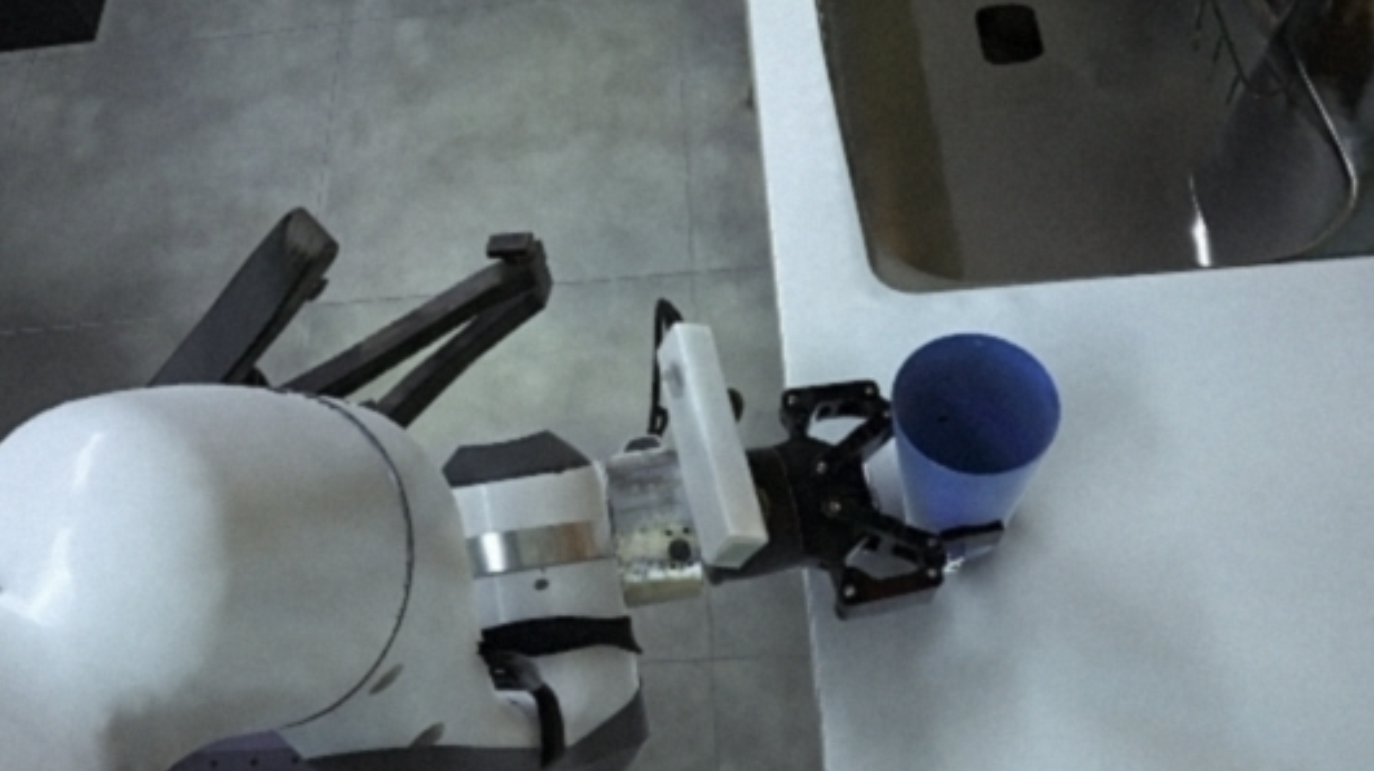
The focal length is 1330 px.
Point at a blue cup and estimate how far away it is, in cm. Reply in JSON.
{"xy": [984, 464], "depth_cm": 82.2}
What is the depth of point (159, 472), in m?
0.35
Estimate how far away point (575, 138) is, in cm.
217.3
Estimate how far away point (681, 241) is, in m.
2.03
